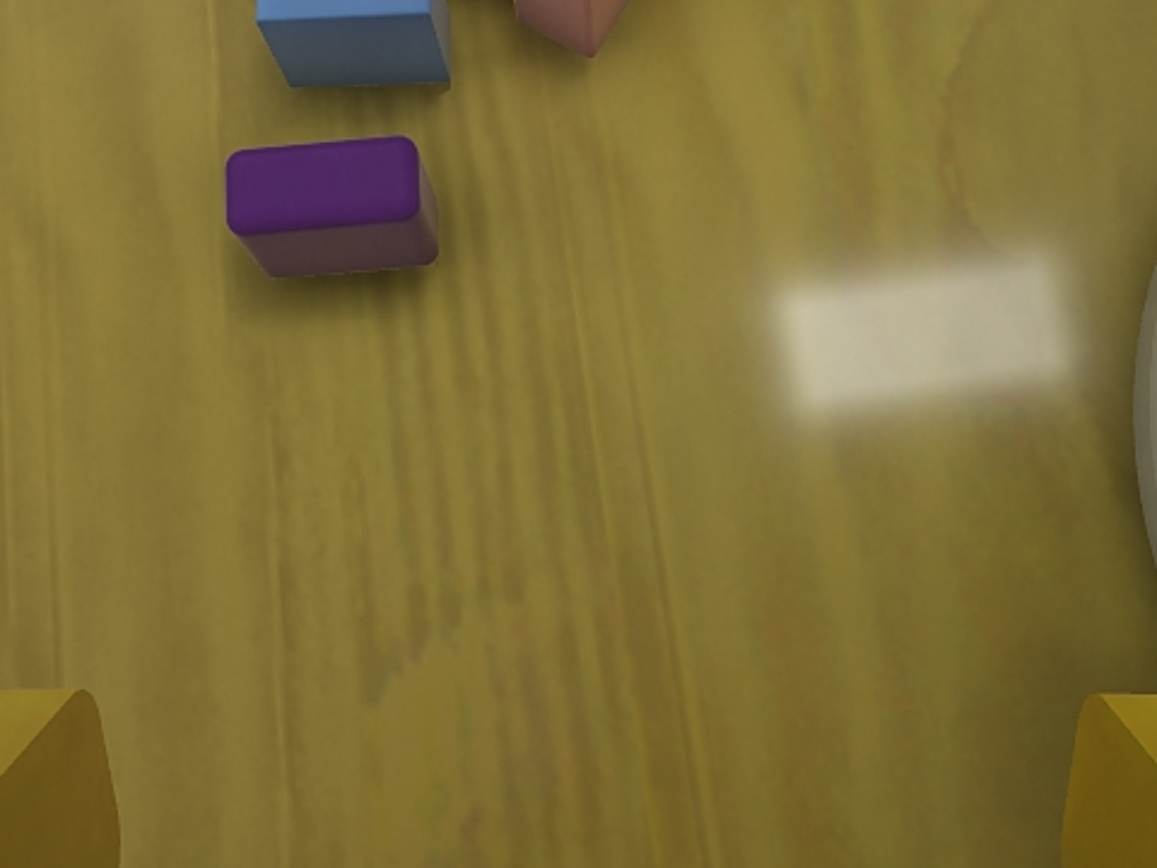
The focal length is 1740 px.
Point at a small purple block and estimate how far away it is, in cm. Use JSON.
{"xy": [292, 232], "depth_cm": 26.3}
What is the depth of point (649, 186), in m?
0.289
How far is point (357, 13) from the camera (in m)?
0.271
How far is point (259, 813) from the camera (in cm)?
26.2
